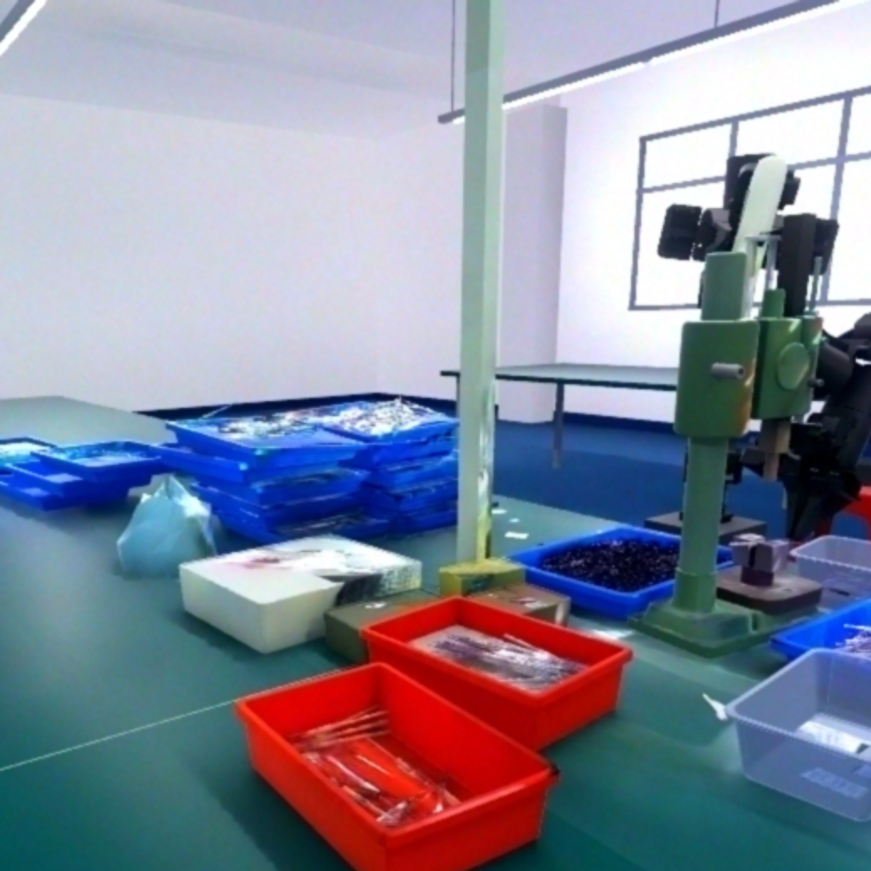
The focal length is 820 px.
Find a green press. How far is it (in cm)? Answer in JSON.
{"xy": [756, 608], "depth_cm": 89.6}
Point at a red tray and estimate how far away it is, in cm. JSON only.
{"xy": [450, 838], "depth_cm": 50.6}
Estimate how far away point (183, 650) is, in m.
0.892
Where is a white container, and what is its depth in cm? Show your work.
Position in the image: (227, 598)
Opposite edges: (193, 615), (420, 567)
Span in pixels = √((420 - 193)² + (615 - 567)²) = 232 px
Actual span ≈ 27.6 cm
Distance from the camera = focal length × actual span / span in pixels = 820 × 27.6 / 232 = 97.6 cm
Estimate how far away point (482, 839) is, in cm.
52.3
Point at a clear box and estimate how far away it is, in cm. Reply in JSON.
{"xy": [781, 698], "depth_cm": 67.1}
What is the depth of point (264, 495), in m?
1.201
